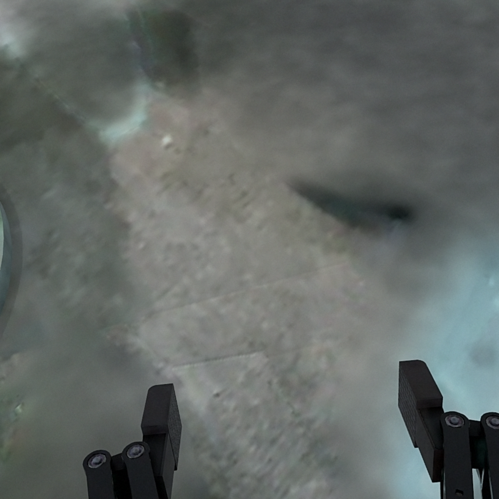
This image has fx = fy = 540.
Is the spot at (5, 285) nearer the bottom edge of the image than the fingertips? no
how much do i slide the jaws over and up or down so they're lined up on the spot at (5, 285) 11.5 cm left / 0.2 cm up
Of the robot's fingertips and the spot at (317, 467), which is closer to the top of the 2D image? the robot's fingertips
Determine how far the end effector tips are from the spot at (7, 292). approximately 13.7 cm
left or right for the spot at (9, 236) left
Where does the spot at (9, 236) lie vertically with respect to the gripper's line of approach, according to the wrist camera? 1.4 cm up
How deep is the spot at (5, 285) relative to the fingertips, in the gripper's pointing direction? approximately 7.4 cm
